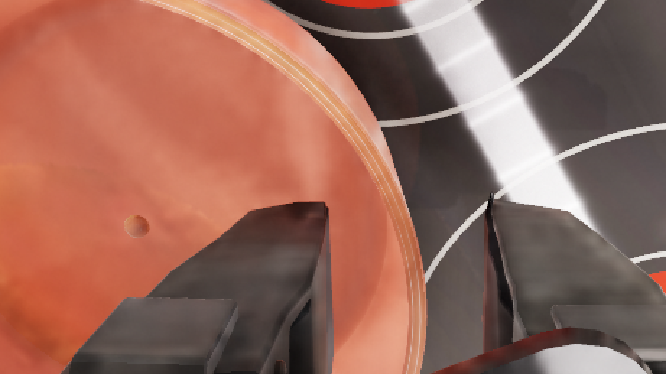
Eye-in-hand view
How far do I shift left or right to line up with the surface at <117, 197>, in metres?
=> Left: 0.049 m
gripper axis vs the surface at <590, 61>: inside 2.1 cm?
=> No
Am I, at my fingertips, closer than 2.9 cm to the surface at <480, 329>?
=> No
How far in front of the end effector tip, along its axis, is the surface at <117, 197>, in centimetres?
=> 2.3 cm
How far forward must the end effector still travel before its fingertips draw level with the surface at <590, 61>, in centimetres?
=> 2.8 cm
